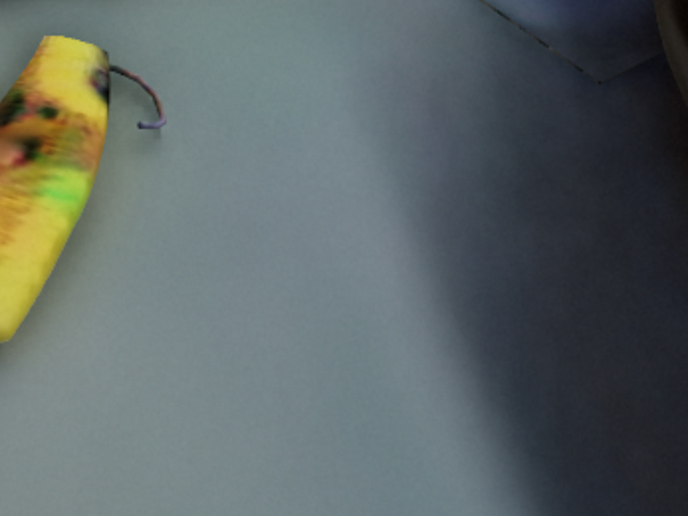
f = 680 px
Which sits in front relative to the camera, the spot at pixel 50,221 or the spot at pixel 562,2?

The spot at pixel 50,221 is the nearer one.

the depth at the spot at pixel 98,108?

Depth: 16.4 centimeters.

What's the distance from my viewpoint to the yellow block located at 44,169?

15.2 centimeters or so.

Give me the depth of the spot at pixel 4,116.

About 15.6 centimeters.

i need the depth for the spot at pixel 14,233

The depth is 14.4 centimeters.

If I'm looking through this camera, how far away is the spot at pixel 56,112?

I'd say 15.9 centimeters.

